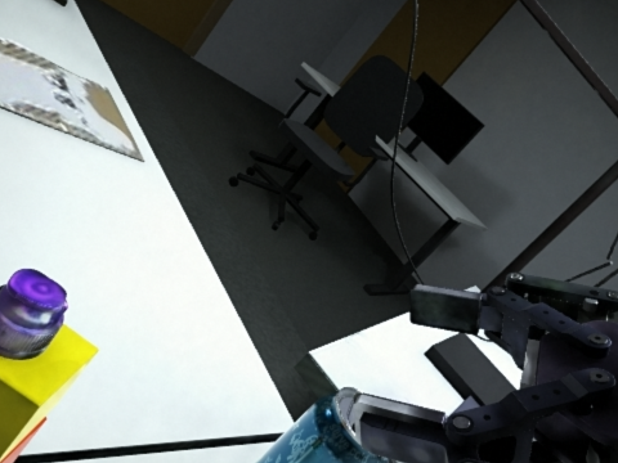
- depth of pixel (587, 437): 195 mm
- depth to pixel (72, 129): 769 mm
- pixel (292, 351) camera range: 2190 mm
